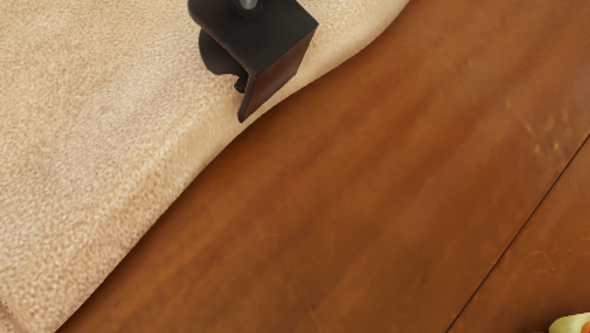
1. Which one's further back, the black clamp at pixel column 247, row 19 or the surface at column 426, row 281?
The surface at column 426, row 281, it's more distant.
2. What distance separates the surface at column 103, row 28 from the camera?
Maybe 30.7 cm.
3. is the surface at column 560, row 299 closer than 60 cm to the camera
Return a boolean.
true
